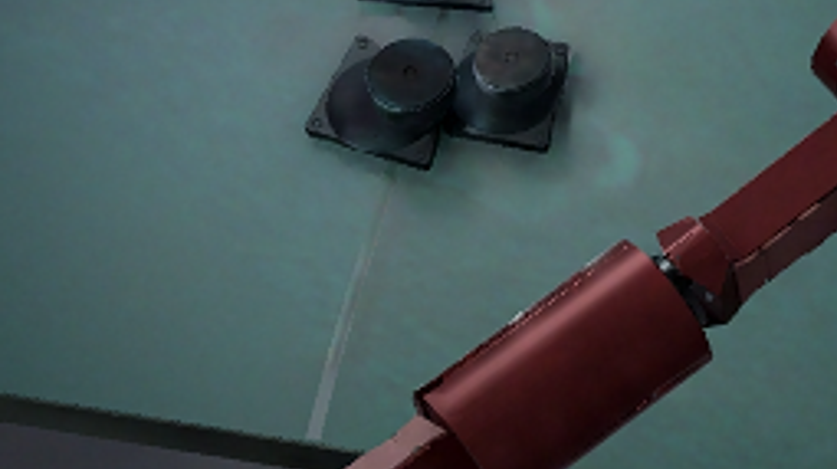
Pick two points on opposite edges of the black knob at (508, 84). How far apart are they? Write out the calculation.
Physical size ≈ 5.4 cm
Edges: (494, 144), (522, 29)
Size in the image = √((522 − 494)² + (144 − 29)²) = 118 px
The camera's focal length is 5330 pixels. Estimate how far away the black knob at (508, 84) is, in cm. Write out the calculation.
Distance = focal length × physical size ÷ size in the image = 5330 × 5.4 ÷ 118 = 243.9 cm
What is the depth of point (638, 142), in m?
2.443
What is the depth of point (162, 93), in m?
2.478
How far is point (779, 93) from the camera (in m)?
2.451
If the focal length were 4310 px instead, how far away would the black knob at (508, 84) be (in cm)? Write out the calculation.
Distance = focal length × physical size ÷ size in the image = 4310 × 5.4 ÷ 118 = 197.2 cm
